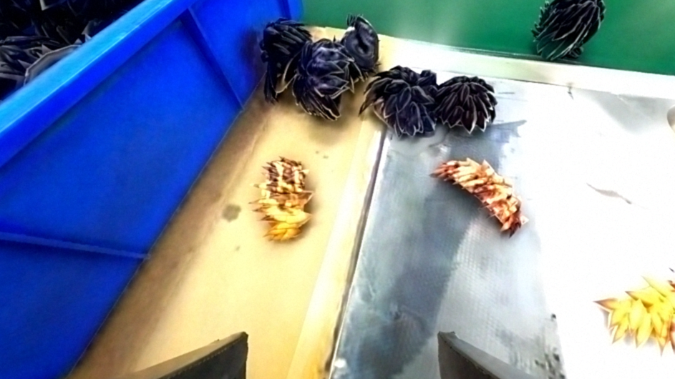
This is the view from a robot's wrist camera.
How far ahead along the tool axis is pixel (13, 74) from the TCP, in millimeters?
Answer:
Along where the gripper points, the separation between its tips and pixel (13, 74) is 28 millimeters.
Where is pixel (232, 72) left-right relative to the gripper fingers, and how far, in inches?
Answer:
The side offset from the fingertips to pixel (232, 72) works out to 4 inches left.
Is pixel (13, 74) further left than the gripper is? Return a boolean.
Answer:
true
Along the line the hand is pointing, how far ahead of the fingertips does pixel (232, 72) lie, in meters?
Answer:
Along the gripper's pointing direction, pixel (232, 72) lies ahead of the fingertips by 0.11 meters.
